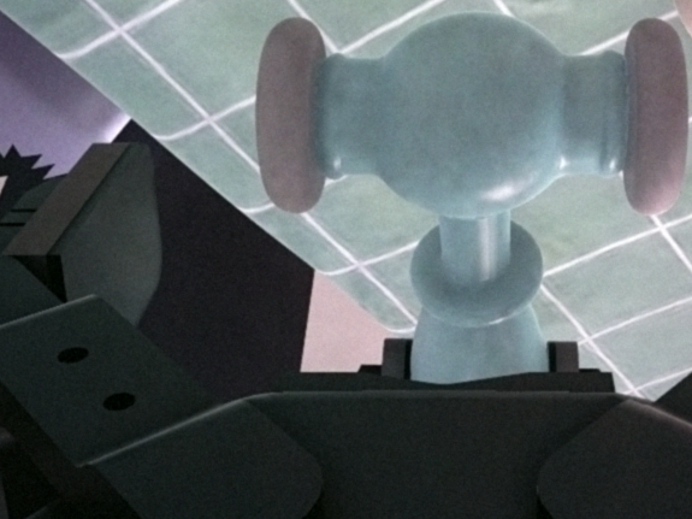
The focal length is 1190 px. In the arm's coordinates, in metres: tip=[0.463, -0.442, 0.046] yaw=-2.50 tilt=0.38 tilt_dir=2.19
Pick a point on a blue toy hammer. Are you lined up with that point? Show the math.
Blue toy hammer: pixel (495, 148)
Spot straight below the gripper: (461, 80)
Gap right in the image ≈ 0.005 m
Gap up in the image ≈ -0.008 m
Image right, in the arm's axes = (cos(yaw), sin(yaw)) = (cos(-2.50), sin(-2.50)) = (-0.801, -0.598)
Image up, in the arm's axes = (-sin(yaw), cos(yaw)) = (0.598, -0.801)
Move = gap right × image right + gap up × image up = 0.005 × (-0.801, -0.598) + (-0.008) × (0.598, -0.801) = (-0.009, 0.003) m
New position = tip + move = (0.463, -0.442) + (-0.009, 0.003) = (0.454, -0.439) m
Distance to move = √((-0.009)² + 0.003²) = 0.009 m
Lined up (within 0.02 m)? 0.009 < 0.02, so yes
